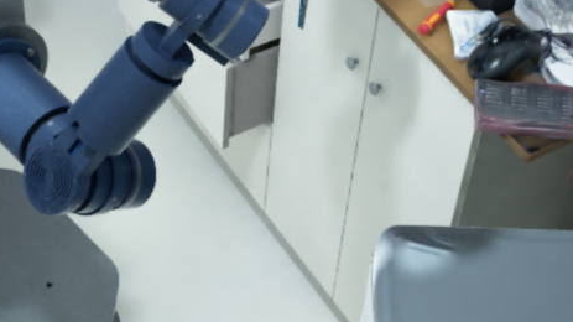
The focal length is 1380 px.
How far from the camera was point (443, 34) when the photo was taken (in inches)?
85.00

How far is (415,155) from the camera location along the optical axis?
233.8 centimetres

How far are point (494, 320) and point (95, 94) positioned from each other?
61.4 centimetres

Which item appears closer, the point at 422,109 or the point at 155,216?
the point at 422,109

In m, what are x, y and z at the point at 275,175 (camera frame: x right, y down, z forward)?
(-0.023, 0.030, 2.885)

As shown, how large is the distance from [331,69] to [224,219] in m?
0.693

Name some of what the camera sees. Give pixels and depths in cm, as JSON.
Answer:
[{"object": "black computer mouse", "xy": [508, 45], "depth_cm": 206.5}, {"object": "screwdriver bit case", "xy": [529, 98], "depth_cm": 202.9}]

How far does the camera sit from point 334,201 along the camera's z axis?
2680 millimetres

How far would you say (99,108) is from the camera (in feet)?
5.303

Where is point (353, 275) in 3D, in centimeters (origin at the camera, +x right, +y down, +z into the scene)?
(13.2, 22.7, 273.2)

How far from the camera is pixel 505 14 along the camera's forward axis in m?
2.201

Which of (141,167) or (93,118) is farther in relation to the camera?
(141,167)

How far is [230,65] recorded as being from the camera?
2612 millimetres

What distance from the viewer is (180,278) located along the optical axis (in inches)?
116.67

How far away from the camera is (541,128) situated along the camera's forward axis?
2.010m

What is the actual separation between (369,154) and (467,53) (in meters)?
0.414

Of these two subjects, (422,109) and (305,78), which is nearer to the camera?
(422,109)

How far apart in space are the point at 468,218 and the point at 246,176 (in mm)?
796
